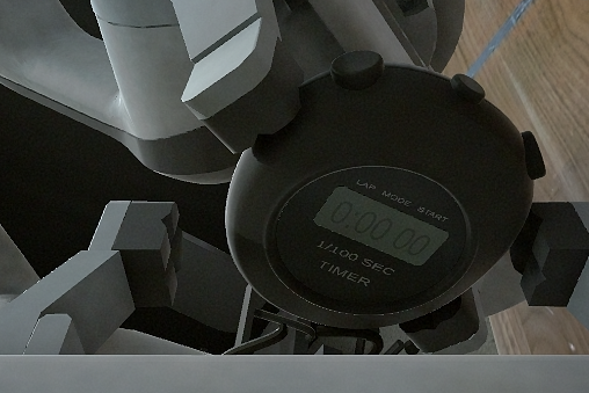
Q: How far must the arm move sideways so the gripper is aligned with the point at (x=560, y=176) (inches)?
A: 7.4 inches to the right.
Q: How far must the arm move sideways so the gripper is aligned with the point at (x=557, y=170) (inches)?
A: 7.4 inches to the right.
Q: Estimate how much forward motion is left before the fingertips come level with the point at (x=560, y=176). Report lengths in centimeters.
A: 25.3 centimeters.
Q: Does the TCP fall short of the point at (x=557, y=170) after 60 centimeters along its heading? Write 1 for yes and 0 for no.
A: 0
